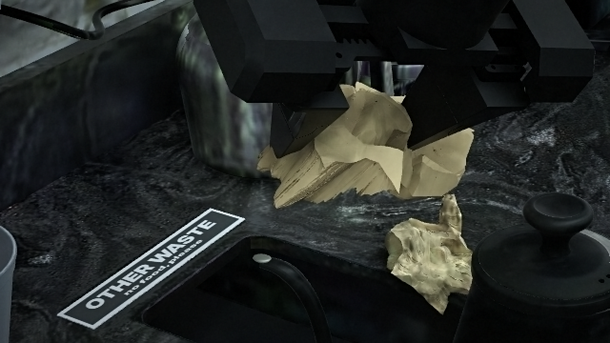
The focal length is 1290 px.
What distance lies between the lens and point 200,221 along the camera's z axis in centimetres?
101.3

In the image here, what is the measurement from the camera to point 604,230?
39.02 inches

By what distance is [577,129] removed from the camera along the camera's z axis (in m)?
1.155

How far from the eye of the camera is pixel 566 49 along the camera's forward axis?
585 millimetres

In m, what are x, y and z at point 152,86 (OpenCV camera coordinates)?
(-0.138, -0.077, 1.169)

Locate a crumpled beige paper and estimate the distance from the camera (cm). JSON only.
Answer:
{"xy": [442, 251], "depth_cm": 91.0}

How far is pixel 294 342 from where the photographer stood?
1.202 metres

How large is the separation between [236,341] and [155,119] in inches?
9.12

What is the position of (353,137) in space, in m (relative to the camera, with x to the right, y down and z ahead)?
(0.022, -0.016, 0.593)

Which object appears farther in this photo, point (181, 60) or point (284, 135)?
point (181, 60)

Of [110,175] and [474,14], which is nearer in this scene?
[474,14]

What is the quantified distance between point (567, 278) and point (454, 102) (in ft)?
0.329

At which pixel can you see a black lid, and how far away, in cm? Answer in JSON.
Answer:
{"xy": [555, 242], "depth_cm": 62.3}

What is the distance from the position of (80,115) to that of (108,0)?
108mm

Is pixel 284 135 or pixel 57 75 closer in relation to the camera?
pixel 284 135

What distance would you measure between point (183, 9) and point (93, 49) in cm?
12.4

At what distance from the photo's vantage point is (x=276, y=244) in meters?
0.991

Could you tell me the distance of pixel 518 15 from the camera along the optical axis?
589 millimetres

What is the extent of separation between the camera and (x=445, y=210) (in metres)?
0.940
